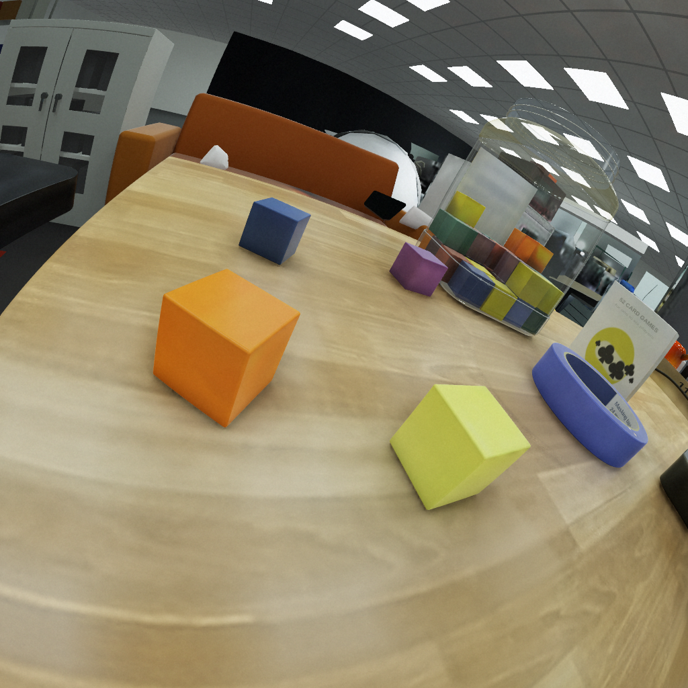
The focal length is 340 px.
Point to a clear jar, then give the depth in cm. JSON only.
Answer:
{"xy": [564, 205], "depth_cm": 21.4}

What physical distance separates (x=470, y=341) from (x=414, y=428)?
0.430ft

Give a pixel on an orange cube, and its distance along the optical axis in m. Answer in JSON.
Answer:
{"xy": [218, 365], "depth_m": 0.071}

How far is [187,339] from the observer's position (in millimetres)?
71

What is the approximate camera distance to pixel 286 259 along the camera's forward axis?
178 millimetres

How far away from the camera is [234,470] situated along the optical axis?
72 mm

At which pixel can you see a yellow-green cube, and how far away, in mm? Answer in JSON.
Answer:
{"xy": [438, 450], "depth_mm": 85}

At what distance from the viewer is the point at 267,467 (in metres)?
0.077

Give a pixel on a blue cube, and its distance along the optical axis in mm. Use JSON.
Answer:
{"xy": [277, 235], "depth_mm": 162}

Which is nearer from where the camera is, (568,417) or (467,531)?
(467,531)

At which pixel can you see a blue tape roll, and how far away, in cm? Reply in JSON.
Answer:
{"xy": [608, 438], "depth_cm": 15.3}

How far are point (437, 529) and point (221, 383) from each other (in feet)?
0.223

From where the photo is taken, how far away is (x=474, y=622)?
0.197ft

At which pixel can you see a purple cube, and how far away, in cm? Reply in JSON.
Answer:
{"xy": [427, 275], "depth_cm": 22.5}

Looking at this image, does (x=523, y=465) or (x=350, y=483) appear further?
(x=523, y=465)

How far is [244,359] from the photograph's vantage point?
6.8 cm

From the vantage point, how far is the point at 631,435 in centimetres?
14.8

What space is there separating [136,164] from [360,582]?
1.687 meters

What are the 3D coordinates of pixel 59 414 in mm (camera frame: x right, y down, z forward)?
(-65, 16, 58)

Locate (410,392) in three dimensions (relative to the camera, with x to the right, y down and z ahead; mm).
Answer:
(26, 19, 130)

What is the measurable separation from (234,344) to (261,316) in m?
0.013

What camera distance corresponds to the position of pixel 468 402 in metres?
0.089

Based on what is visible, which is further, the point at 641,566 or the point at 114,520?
the point at 641,566
